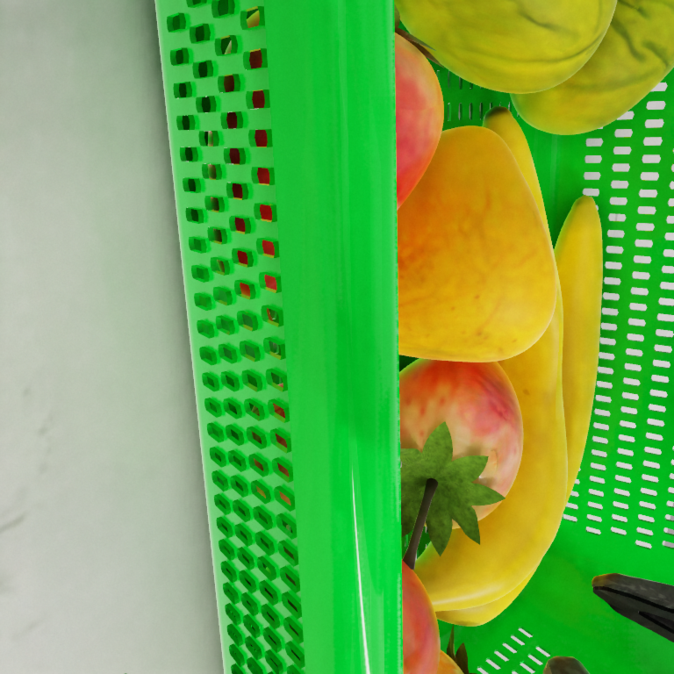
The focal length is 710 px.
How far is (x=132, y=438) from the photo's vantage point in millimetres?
202

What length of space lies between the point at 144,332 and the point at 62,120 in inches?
2.31

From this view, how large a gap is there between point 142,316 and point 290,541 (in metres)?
0.08

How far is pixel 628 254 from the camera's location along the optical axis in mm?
314

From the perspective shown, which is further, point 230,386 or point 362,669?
point 230,386

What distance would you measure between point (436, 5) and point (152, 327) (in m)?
0.13

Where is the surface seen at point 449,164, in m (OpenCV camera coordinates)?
(0.034, -0.052, 0.215)

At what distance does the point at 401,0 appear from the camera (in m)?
0.22

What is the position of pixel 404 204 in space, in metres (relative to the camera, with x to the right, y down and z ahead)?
(0.020, -0.040, 0.214)

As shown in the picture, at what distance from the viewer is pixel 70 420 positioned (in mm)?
188

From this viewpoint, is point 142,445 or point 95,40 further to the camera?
point 142,445

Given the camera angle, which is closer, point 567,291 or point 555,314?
point 555,314

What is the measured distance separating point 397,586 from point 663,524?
26.2 cm

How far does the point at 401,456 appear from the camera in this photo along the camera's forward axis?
0.748 ft

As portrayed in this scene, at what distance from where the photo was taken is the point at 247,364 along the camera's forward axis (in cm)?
16.6

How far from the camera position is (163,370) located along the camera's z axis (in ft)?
0.67

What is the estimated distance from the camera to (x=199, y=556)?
0.23m

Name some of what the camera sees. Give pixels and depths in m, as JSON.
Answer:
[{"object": "green plastic basket", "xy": [315, 204], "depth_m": 0.100}]
